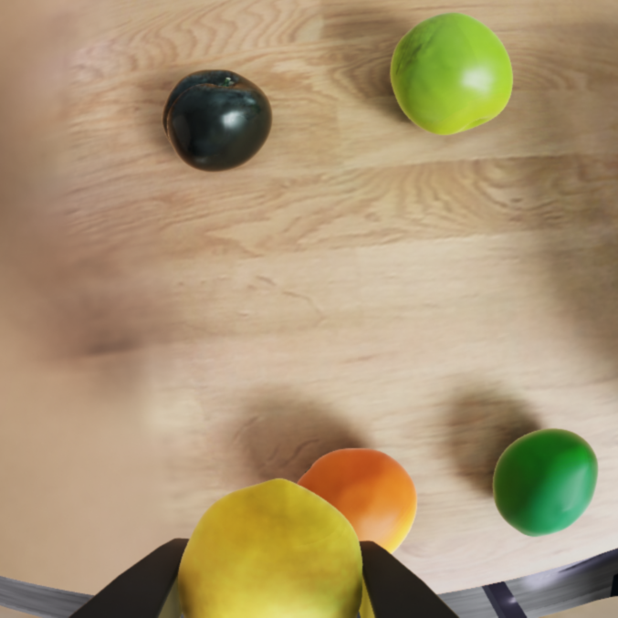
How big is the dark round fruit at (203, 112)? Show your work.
Actual size ≈ 6.5 cm
Edges: (170, 90), (260, 150)
Size in the image = √((260 - 170)² + (150 - 90)²) = 108 px
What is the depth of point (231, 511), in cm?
14.1
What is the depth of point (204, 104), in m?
0.248
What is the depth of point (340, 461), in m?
0.234
